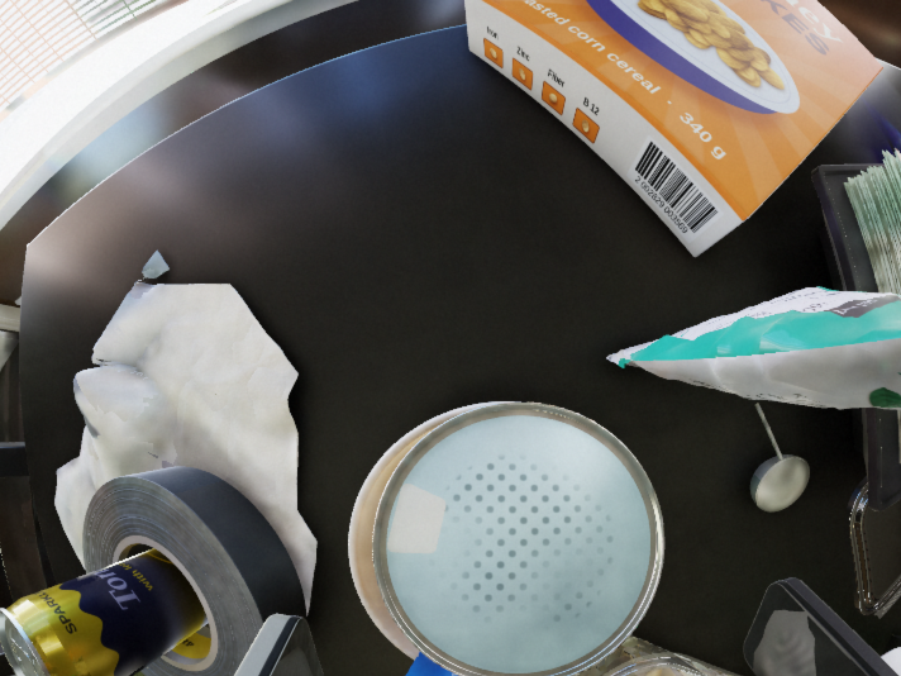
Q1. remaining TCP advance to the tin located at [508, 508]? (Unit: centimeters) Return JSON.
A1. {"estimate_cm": 4.3}

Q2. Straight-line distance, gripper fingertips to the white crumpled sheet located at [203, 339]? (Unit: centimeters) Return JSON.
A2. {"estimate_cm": 24.2}

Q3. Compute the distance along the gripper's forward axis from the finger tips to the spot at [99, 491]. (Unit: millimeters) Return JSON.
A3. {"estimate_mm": 89}

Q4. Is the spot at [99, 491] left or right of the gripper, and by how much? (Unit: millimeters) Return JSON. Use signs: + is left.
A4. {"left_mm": 233}

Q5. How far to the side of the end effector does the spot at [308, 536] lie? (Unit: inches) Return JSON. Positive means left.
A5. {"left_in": 4.1}

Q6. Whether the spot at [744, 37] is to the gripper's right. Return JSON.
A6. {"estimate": true}

